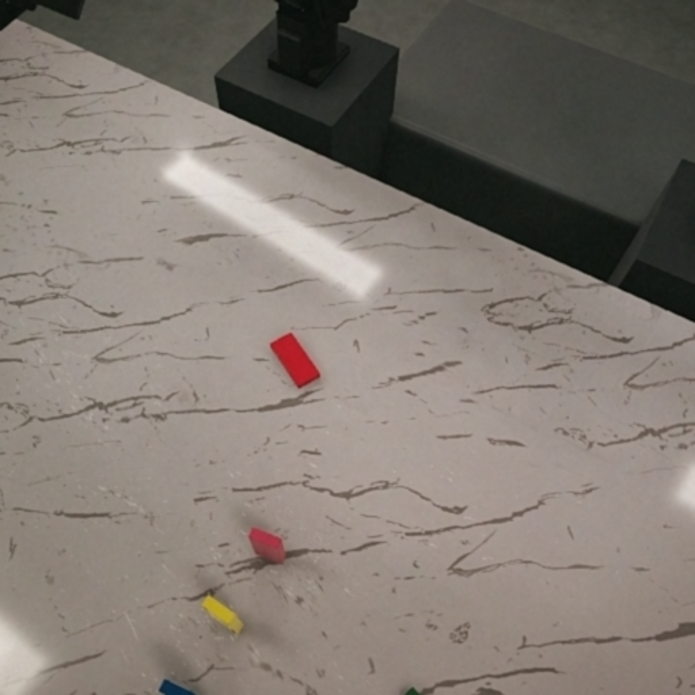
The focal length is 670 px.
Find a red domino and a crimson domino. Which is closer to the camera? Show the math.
Red domino: at (284, 348), depth ≈ 51.8 cm
Crimson domino: at (261, 539), depth ≈ 40.8 cm
Comparison: 40.8 < 51.8
Closer: crimson domino
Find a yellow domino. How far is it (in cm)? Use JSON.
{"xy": [217, 610], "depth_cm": 38.7}
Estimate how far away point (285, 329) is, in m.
0.533
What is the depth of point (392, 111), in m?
0.788
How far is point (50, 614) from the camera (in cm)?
42.5
